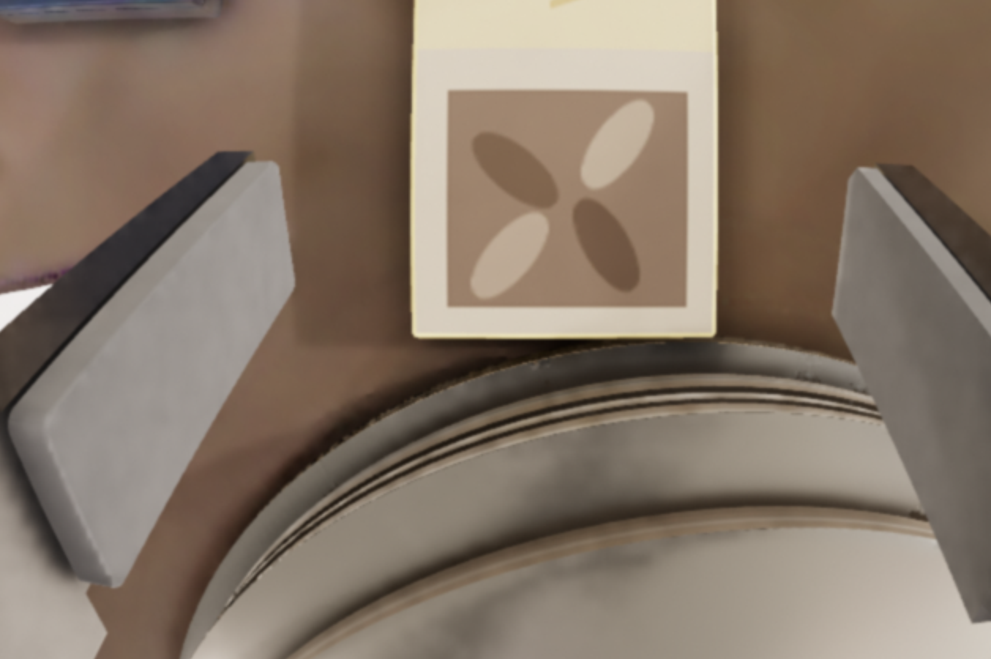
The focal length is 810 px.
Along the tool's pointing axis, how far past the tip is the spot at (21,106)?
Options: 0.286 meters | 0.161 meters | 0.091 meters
0.091 meters

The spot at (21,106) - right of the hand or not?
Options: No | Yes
No

